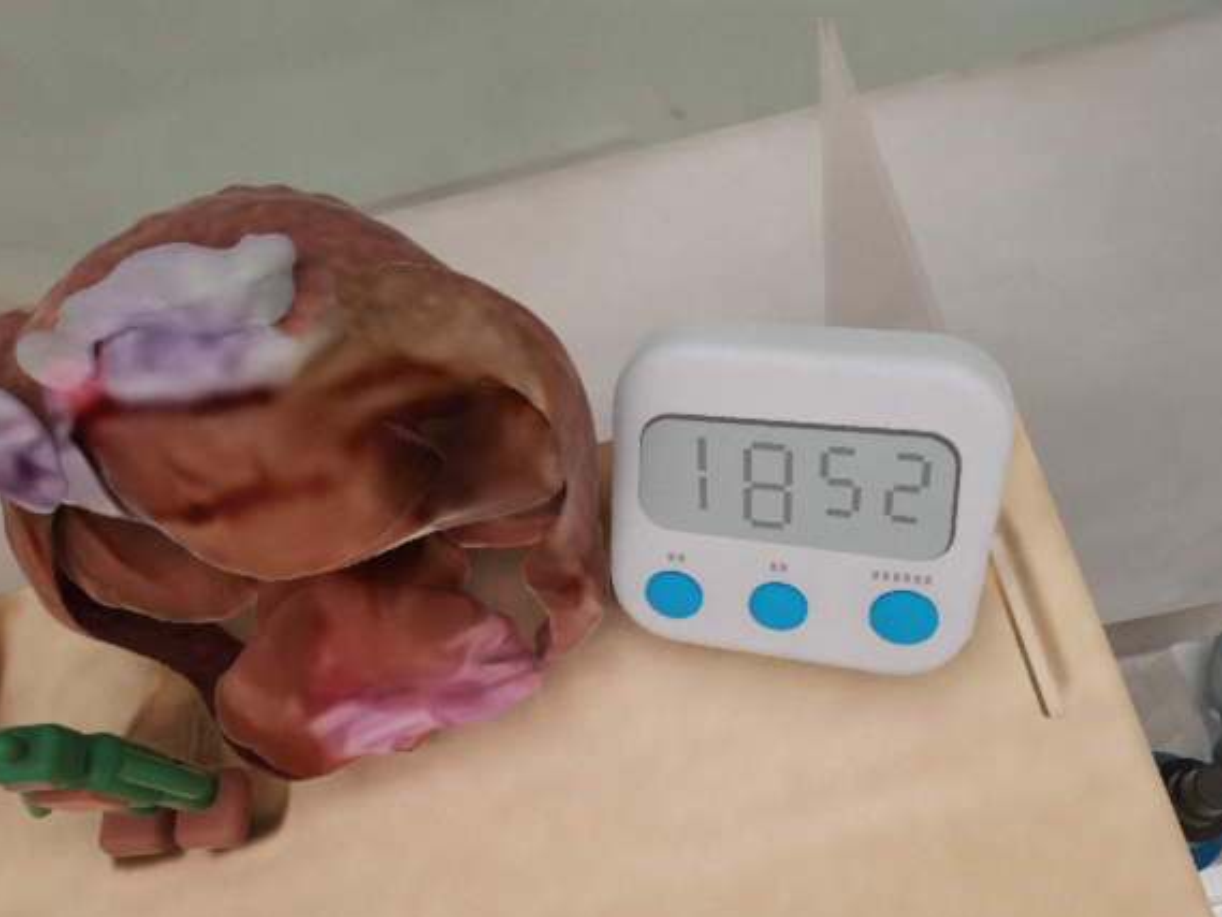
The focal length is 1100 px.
<question>Could a parallel gripper set to 10cm close around the white digital timer?</question>
<answer>Yes.</answer>
<question>How much is the width of the brown toy @ (121,404), in centimeters?</question>
<answer>The brown toy @ (121,404) is roughly 9.3cm across.</answer>
<question>Which has more distance from the camera: the brown toy @ (121,404) or the white digital timer?</question>
<answer>Between the white digital timer and the brown toy @ (121,404), the more distant from the lens is the white digital timer.</answer>
<question>Find the distance between the brown toy @ (121,404) and the white digital timer @ (907,441). (Unit: centimeters)</question>
<answer>The distance separating the brown toy @ (121,404) and the white digital timer @ (907,441) is roughly 10.1cm.</answer>
